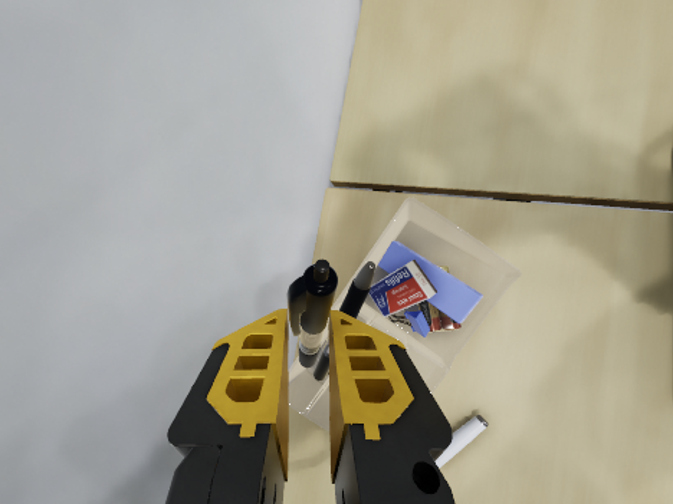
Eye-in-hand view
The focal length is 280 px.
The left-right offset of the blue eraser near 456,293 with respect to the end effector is 10 centimeters right.
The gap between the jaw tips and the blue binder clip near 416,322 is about 11 centimeters.
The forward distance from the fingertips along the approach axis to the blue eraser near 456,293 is 5 centimeters.
